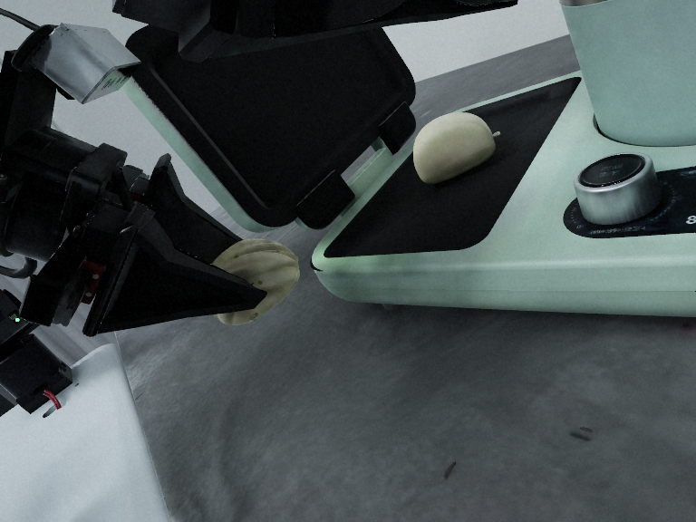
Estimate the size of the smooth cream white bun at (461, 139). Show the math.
Real size ≈ 6.1 cm
Endpoints: (414, 163), (488, 126)
Apparent size = √((488 - 414)² + (163 - 126)²) = 83 px
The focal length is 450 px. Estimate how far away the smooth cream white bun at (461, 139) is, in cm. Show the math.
Depth = focal length × real size / apparent size = 450 × 6.1 / 83 = 33.1 cm
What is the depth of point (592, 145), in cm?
27.7
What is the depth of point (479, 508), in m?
0.197
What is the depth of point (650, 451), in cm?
18.1
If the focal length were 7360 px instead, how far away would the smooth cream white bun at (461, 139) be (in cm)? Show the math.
Depth = focal length × real size / apparent size = 7360 × 6.1 / 83 = 540.9 cm
